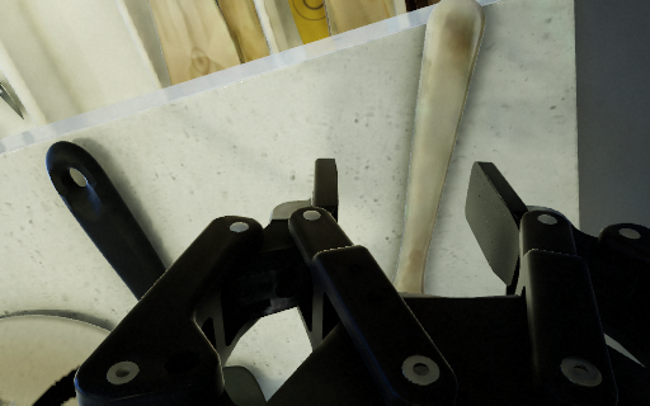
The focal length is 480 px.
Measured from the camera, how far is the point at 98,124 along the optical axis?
0.849 ft

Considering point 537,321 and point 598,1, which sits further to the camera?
point 598,1

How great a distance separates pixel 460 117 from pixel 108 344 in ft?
0.710

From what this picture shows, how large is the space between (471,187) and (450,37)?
0.101m

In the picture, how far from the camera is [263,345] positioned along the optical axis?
0.347 metres

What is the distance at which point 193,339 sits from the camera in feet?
0.281

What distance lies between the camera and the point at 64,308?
0.319 m

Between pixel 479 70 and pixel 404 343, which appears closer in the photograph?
pixel 404 343

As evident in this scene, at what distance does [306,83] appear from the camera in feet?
0.836

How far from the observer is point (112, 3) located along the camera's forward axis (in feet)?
1.215

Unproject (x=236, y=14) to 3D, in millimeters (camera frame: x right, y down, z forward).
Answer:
(-62, -133, 343)

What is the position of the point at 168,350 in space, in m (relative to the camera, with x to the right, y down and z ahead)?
(-0.027, 0.025, 0.083)

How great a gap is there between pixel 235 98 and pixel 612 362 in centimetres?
21.3

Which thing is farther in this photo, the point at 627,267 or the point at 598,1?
the point at 598,1

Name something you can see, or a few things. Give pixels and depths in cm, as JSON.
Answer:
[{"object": "wooden spatula", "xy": [427, 163], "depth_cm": 26.9}, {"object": "black turner spatula", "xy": [123, 249], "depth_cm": 27.3}]

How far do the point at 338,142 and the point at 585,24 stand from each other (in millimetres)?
137

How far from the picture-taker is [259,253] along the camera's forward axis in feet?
0.393

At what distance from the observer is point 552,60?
0.257 m
